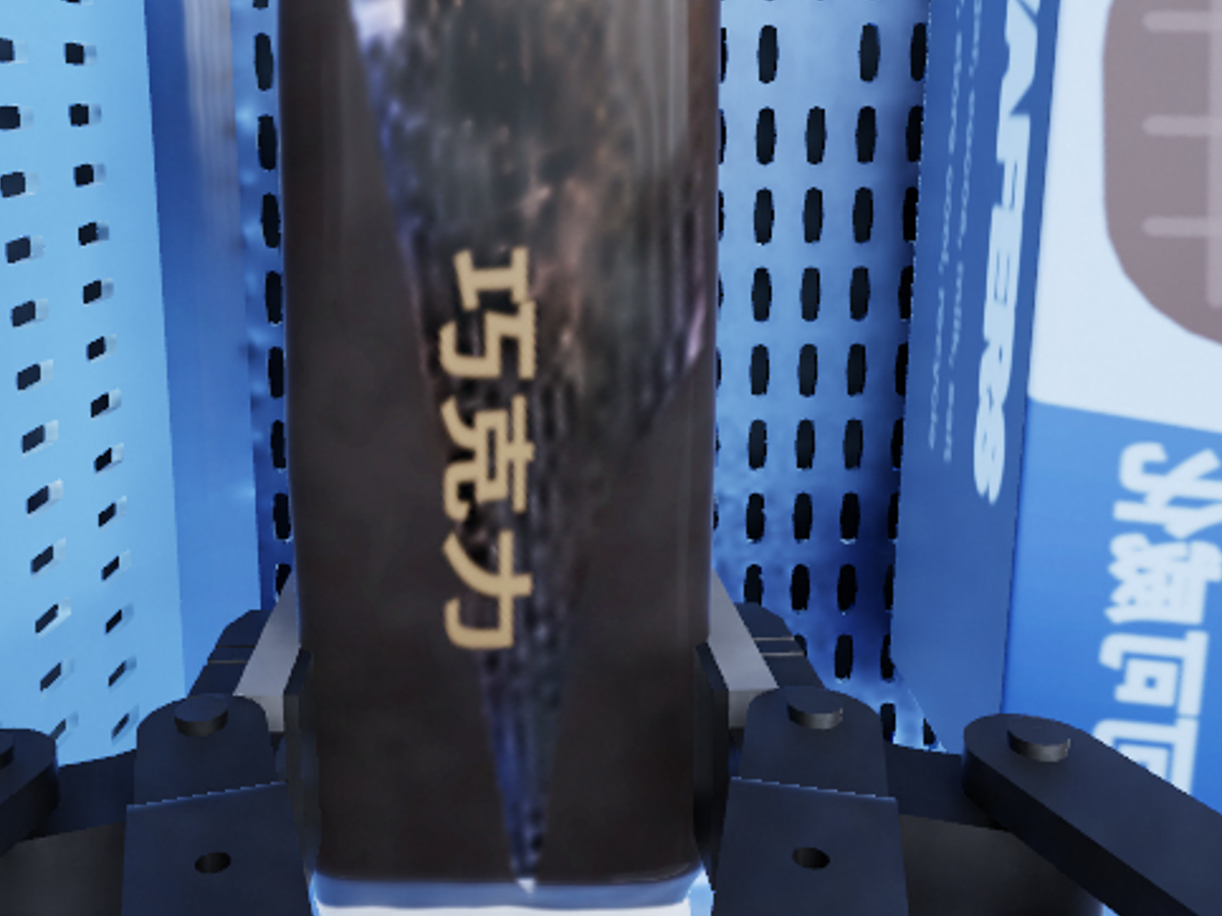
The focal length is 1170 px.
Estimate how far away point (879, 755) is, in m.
0.102
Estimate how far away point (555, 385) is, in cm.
12.1
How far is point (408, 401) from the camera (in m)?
0.122
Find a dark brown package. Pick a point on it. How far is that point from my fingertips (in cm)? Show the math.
Where the fingertips would meet: at (502, 656), depth ≈ 15.0 cm
Dark brown package: at (474, 788), depth ≈ 12.8 cm
Forward = object depth - fingertip depth = 12.8 - 15.0 = -2.2 cm
Right of the fingertips ≈ -0.4 cm
Down from the fingertips ≈ 0.8 cm
Straight-line distance = sqrt(forward^2 + right^2 + down^2) = sqrt((-2.2)^2 + (-0.4)^2 + 0.8^2) = 2.4 cm
